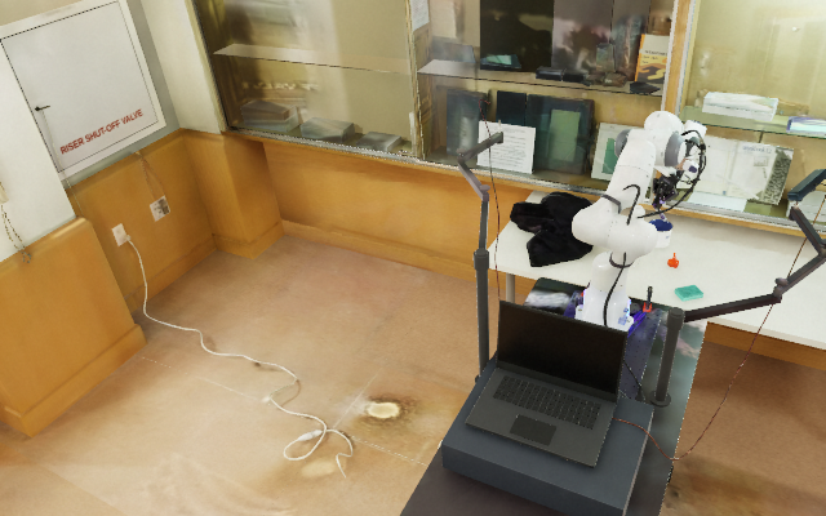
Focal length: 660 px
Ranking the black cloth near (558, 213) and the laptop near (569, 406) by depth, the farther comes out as the black cloth.
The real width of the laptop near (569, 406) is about 35 centimeters.
